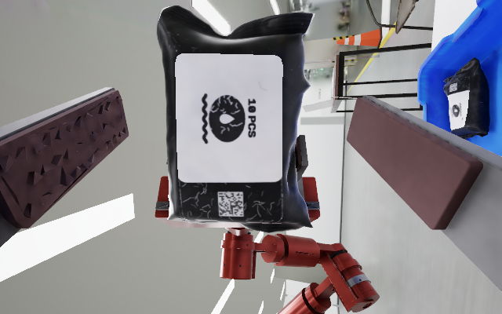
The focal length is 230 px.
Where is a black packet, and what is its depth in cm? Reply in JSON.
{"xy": [243, 68], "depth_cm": 11.4}
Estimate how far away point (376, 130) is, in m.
0.080
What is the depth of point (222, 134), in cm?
11.5
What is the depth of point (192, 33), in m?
0.124
